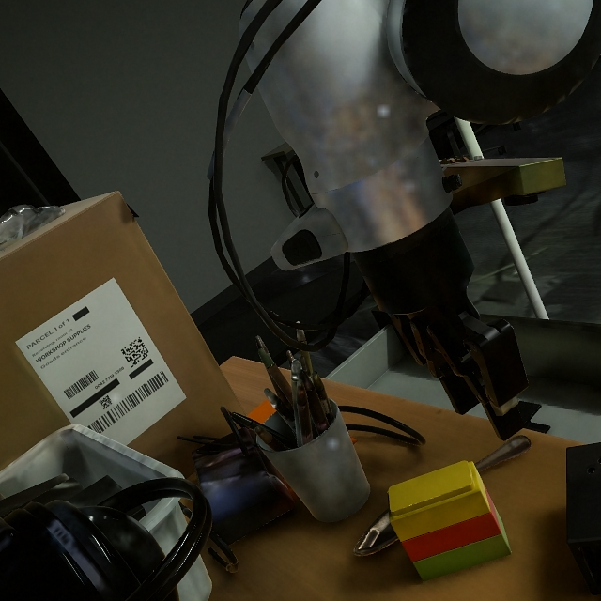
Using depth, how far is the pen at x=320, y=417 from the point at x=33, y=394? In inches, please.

12.1 inches.

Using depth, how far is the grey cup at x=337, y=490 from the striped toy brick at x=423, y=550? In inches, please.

4.4 inches.

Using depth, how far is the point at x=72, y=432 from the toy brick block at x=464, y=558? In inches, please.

14.6 inches.

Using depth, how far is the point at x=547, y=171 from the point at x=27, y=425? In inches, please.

20.7 inches.

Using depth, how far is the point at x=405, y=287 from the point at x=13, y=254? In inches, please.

15.6 inches.

